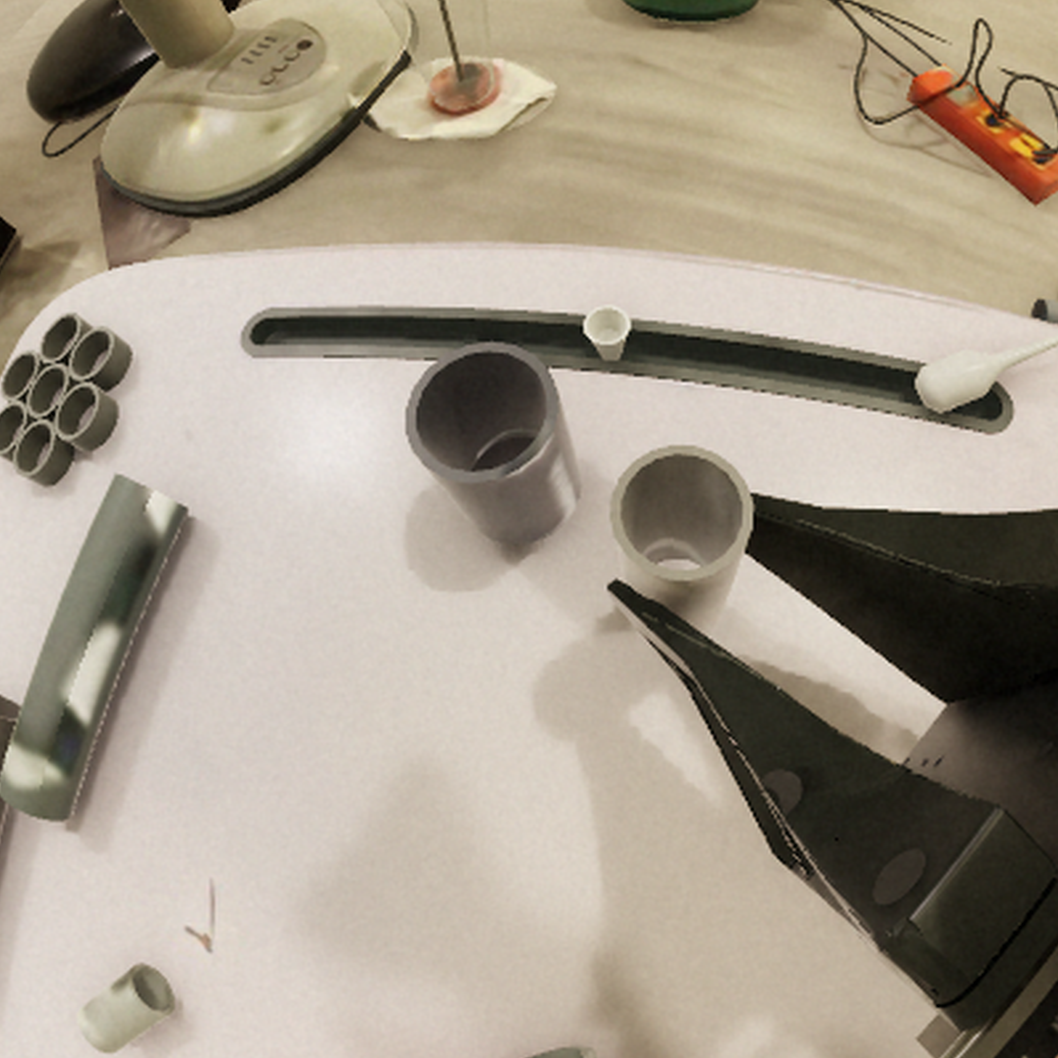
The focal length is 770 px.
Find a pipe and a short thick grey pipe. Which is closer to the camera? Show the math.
Pipe: at (706, 529), depth ~ 18.0 cm
Short thick grey pipe: at (444, 425), depth ~ 21.3 cm
Comparison: 18.0 < 21.3
Closer: pipe
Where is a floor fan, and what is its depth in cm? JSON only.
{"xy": [216, 102], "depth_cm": 53.9}
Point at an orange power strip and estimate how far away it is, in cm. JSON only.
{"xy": [1011, 149], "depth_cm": 49.5}
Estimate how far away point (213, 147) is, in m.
0.547
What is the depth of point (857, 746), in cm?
10.8
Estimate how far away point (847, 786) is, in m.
0.104
